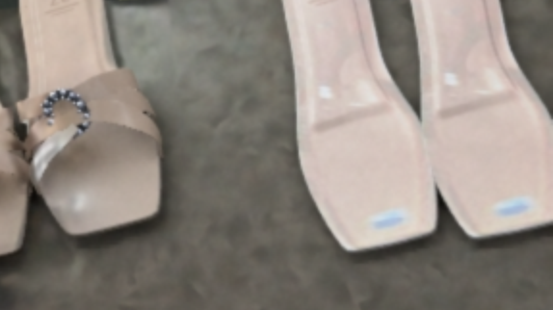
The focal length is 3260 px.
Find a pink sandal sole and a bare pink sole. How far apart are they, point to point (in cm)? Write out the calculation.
Pink sandal sole: pixel (351, 97), depth ≈ 229.0 cm
Bare pink sole: pixel (482, 135), depth ≈ 224.9 cm
Difference across the image ≈ 8.9 cm
Depth difference = 229.0 - 224.9 = 4.1 cm
Straight-line distance = √(difference across the image² + depth difference²) = √(8.9² + 4.1²) = 9.8 cm
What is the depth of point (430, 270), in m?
2.23
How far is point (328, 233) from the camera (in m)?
2.26
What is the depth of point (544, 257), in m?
2.20
